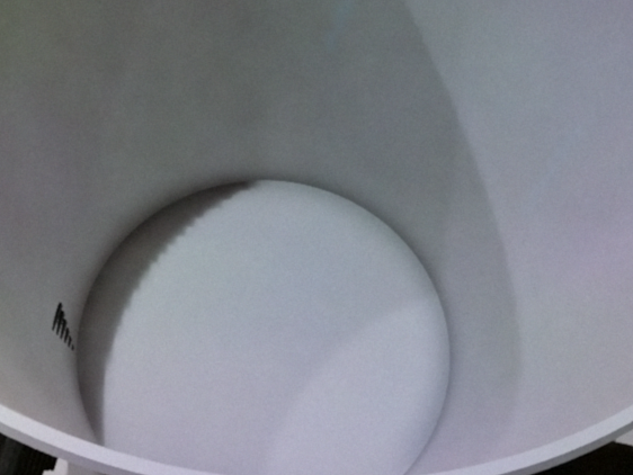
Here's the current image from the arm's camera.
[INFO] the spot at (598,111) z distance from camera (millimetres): 103
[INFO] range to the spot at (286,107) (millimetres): 145
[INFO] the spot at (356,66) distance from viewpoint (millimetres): 135
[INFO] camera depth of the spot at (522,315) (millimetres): 120
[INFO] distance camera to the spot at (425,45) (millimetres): 125
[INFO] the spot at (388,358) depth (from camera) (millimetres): 147
